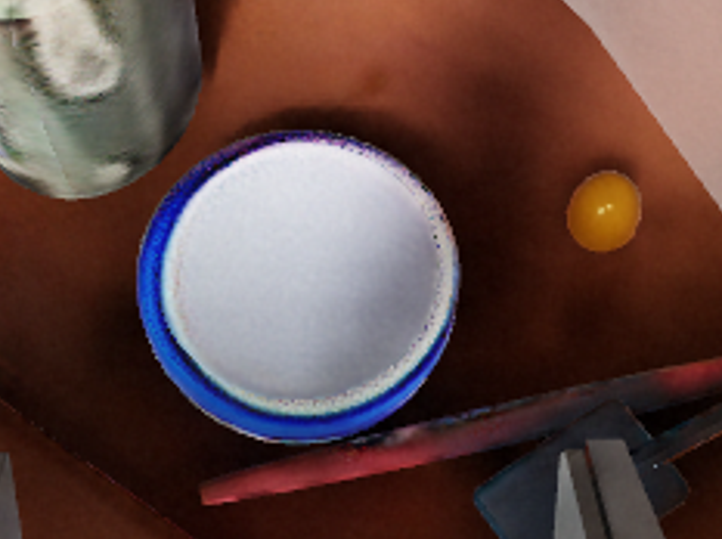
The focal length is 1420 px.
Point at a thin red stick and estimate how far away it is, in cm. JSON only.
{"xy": [494, 425], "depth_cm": 20.3}
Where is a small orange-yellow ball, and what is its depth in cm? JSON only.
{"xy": [596, 205], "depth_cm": 20.6}
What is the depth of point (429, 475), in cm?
20.5
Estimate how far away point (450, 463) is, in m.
0.205
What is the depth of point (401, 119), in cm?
22.3
